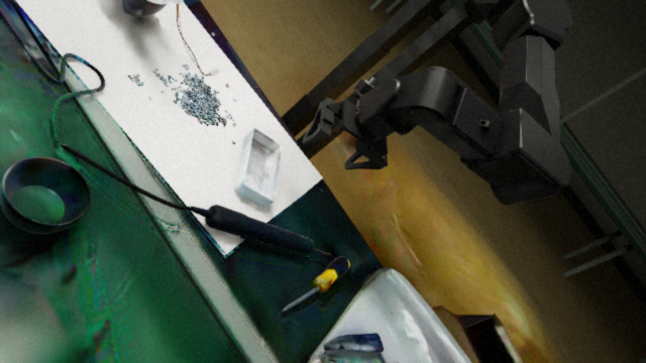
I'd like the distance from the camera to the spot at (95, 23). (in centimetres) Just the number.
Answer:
71.7
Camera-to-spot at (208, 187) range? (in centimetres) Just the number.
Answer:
70.0
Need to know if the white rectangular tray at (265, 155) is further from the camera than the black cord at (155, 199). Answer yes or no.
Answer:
yes
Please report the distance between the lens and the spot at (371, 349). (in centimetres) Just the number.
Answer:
69.6
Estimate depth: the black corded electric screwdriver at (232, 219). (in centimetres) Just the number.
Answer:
65.4
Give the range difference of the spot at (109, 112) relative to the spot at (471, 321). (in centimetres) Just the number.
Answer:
-117.0
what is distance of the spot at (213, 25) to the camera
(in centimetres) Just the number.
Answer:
96.3
